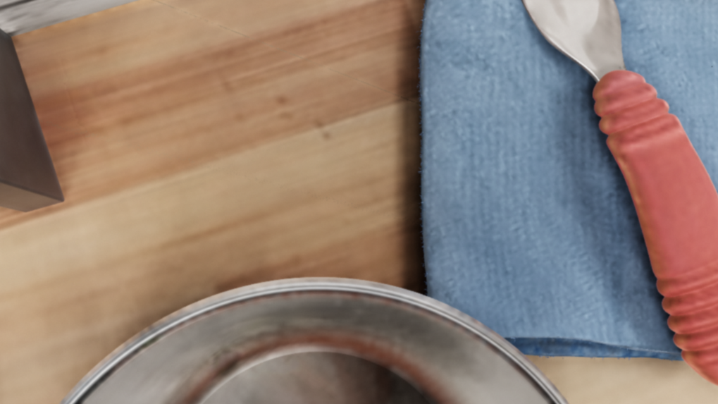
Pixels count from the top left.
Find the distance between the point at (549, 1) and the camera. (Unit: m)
About 0.167 m.

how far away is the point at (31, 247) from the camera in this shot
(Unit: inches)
About 6.2 in.

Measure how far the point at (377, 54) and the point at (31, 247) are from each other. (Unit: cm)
About 10.5 cm.

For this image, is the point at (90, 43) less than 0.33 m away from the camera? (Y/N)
Y.

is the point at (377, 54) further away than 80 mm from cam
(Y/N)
Y.

